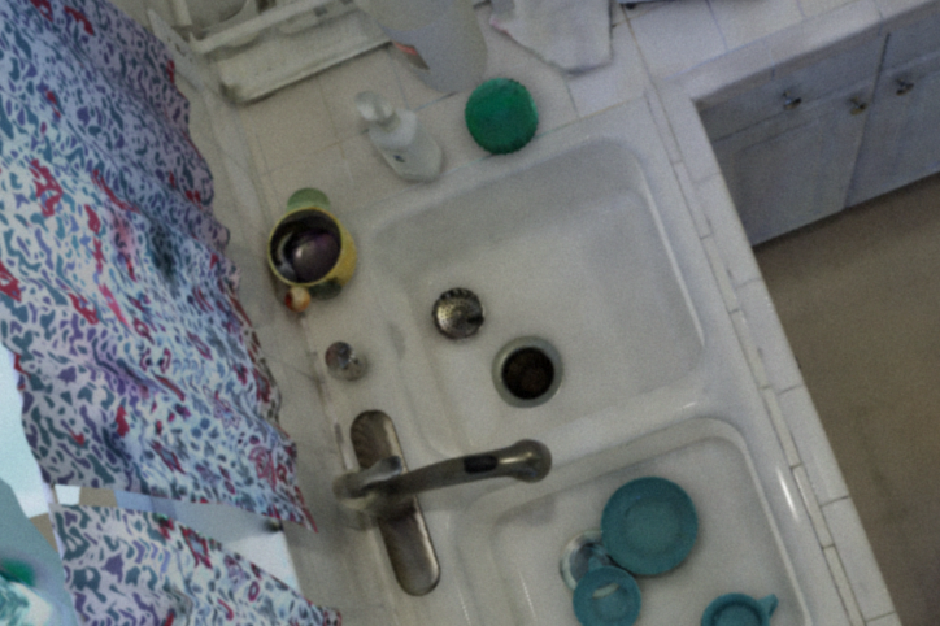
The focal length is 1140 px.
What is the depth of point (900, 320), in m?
2.385
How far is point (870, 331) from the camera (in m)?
2.392
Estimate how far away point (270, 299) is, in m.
1.538
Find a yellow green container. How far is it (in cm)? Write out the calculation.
Pixel: (320, 253)
Endpoints: (289, 197), (330, 299)
Size in pixels = sqrt((330 - 289)^2 + (299 - 197)^2) = 110 px
Real size: about 15.0 cm
Depth = focal length * real size / size in pixels = 1140 * 15.0 / 110 = 155.5 cm
